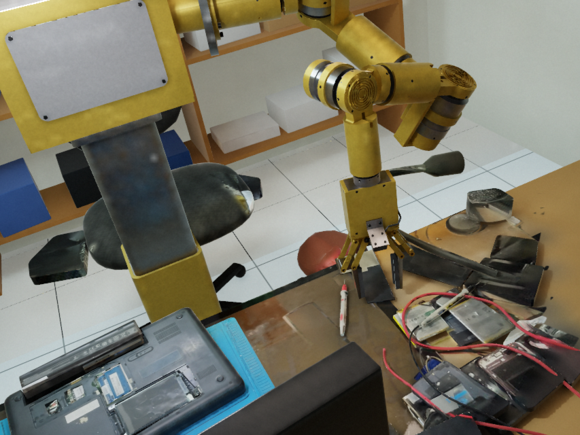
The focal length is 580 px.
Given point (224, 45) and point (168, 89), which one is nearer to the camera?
point (168, 89)

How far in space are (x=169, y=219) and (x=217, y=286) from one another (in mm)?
1052

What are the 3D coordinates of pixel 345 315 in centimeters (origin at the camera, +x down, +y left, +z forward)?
(17.4, -9.9, 101.9)

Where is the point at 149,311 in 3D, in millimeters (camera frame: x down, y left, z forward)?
(209, 313, 1293)

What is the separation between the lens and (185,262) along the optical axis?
1267 mm

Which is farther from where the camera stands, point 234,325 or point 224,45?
point 224,45

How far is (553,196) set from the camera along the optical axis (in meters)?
1.225

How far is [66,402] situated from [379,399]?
0.667m

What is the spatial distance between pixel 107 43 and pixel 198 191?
0.964 metres

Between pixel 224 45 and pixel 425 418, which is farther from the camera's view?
pixel 224 45

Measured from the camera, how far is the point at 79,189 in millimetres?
2526

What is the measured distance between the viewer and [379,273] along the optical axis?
3.624 feet

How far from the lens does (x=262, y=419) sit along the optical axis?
1.364 ft

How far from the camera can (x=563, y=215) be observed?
116.8 centimetres

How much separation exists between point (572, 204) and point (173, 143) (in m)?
1.932

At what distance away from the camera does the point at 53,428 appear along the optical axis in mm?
891

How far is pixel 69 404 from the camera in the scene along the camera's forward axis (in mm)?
937
